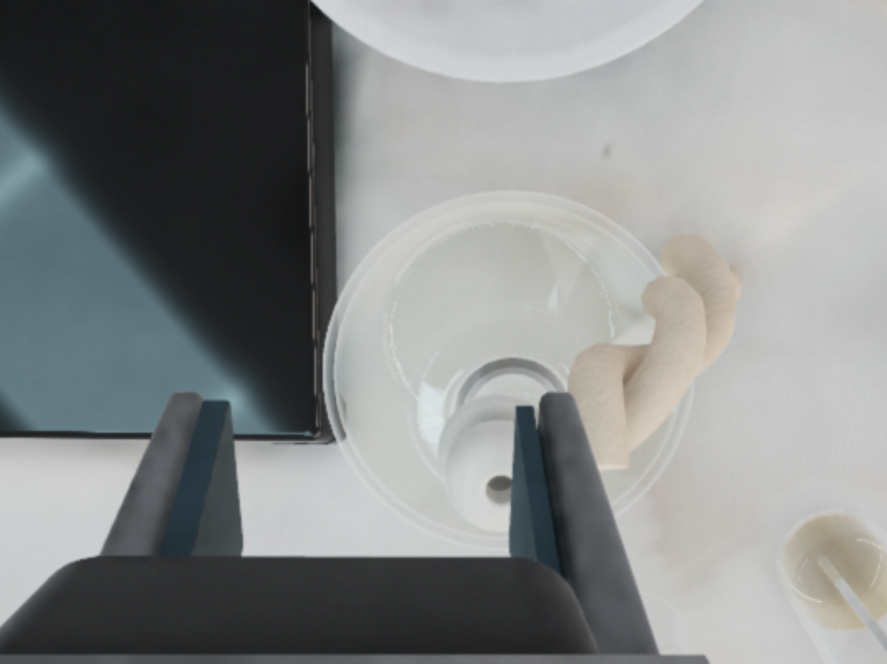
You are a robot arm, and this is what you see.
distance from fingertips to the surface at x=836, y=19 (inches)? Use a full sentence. Measured from the fingertips, the surface at x=836, y=19 is 7.2 inches away.
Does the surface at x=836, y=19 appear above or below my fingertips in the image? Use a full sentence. The surface at x=836, y=19 appears above the fingertips in the image.
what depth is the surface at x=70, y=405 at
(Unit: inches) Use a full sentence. The z-distance from the camera to the surface at x=70, y=405 is 11.0 inches.
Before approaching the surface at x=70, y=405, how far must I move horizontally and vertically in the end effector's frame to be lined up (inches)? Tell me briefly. It's 3.1 inches to the left and 2.8 inches down.
